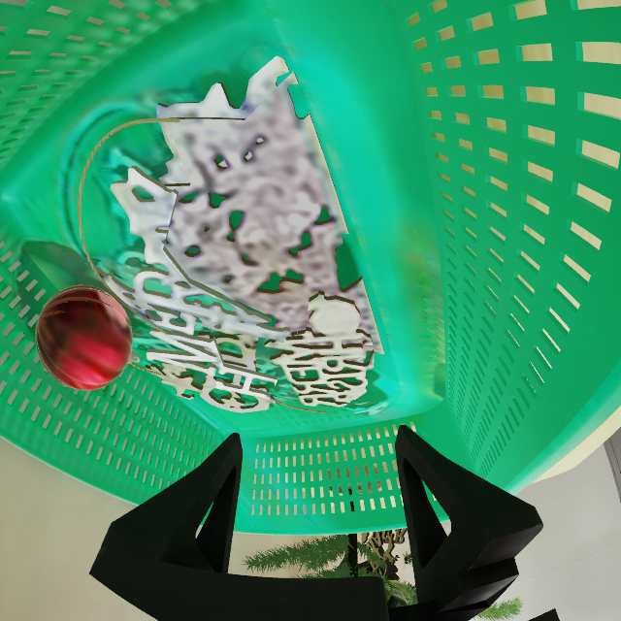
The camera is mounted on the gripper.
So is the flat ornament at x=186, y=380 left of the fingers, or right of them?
left

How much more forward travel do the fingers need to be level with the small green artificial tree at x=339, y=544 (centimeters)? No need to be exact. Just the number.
6

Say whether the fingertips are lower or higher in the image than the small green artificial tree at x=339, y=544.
Higher.

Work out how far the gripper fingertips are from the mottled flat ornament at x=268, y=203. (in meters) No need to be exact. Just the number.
0.10

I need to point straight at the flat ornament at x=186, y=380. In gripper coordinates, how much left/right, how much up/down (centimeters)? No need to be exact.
left by 9, down by 2

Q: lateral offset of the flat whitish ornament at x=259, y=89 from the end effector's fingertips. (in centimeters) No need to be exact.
left by 2

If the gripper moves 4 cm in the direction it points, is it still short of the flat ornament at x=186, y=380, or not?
Yes.

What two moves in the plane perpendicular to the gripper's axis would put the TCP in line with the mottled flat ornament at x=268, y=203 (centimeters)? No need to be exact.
left by 2, up by 10

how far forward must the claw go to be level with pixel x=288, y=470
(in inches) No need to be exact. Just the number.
3

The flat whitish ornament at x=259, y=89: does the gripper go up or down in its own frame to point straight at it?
up

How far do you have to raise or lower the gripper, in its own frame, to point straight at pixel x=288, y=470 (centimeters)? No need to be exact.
down by 12

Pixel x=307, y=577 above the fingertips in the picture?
No.

